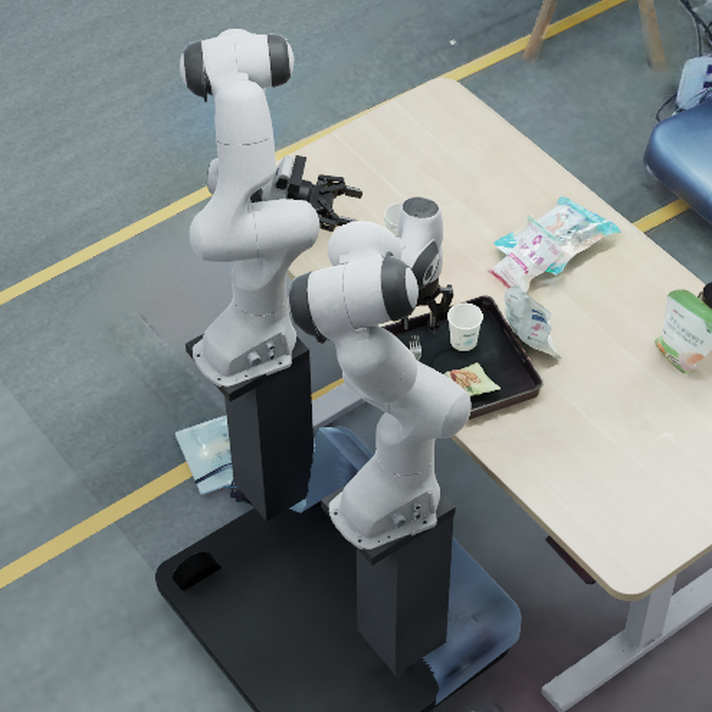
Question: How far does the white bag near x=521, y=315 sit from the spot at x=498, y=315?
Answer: ~0.13 m.

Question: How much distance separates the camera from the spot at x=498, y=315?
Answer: ~3.74 m.

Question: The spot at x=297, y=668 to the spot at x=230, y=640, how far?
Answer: ~0.17 m.

